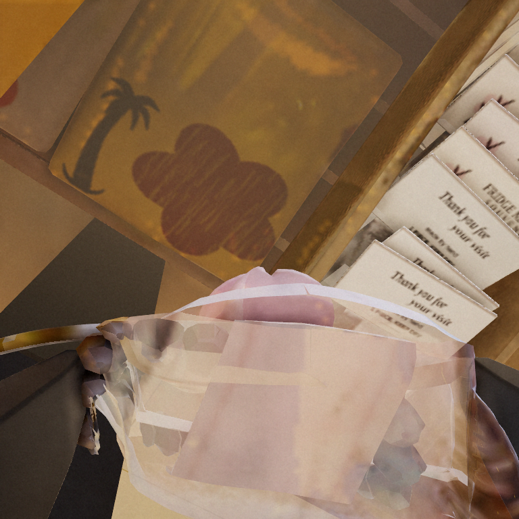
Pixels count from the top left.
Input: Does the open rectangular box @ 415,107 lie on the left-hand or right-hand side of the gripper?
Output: Right
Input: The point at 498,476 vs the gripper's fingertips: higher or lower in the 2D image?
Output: Lower
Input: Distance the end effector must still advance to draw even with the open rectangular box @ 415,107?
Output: 120 mm
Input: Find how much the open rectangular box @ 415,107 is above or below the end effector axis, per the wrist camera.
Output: Up by 50 mm
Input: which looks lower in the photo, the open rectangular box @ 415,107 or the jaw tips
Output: The jaw tips
